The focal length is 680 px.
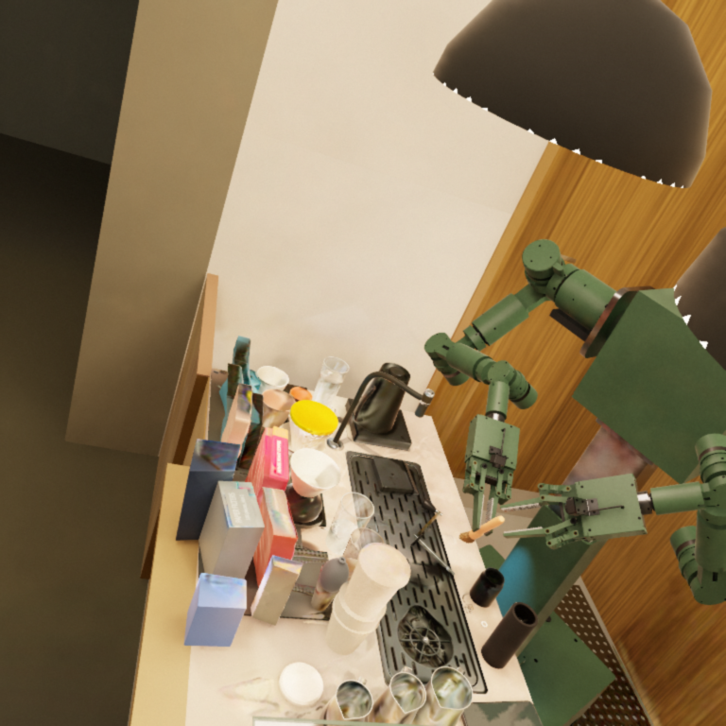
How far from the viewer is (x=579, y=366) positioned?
2588 mm

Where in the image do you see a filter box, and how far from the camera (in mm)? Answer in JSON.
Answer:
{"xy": [237, 525], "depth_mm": 1105}

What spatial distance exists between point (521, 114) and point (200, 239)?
153.5cm

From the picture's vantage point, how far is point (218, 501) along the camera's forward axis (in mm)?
1156

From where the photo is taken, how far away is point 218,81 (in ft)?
6.066

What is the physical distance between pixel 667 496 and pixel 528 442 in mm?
1727

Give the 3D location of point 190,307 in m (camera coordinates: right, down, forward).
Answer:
(-0.565, -0.181, 2.222)

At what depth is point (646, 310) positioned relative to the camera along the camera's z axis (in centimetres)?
140.8

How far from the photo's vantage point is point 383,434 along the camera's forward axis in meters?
1.687

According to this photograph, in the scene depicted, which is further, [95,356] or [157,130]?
[95,356]

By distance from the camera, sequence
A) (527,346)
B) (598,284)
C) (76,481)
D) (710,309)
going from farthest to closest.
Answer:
(527,346) > (76,481) > (598,284) > (710,309)

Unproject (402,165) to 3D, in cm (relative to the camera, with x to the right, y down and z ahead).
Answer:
(11.9, -59.6, 205.3)

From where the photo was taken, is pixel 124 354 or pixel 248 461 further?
pixel 124 354

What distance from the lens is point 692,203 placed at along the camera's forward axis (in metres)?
2.261

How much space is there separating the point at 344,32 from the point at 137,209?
779 mm

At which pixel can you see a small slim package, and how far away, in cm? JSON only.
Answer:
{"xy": [285, 570], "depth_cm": 108.7}

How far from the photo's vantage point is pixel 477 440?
131.8cm

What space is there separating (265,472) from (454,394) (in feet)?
4.855

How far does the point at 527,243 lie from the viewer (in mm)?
2258

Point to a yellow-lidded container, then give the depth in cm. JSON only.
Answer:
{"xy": [308, 423], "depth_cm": 139.5}
